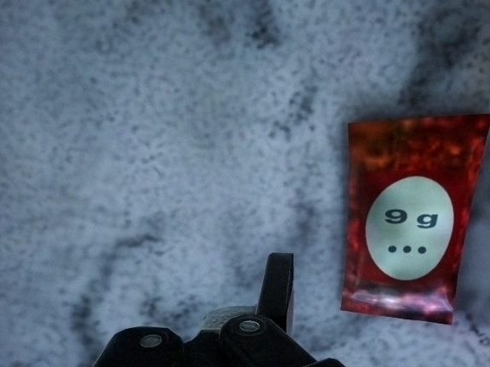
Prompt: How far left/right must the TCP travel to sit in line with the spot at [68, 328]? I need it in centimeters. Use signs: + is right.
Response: -11

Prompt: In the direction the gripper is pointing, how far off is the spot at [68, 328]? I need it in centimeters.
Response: 1

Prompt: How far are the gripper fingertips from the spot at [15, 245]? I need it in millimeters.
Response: 121

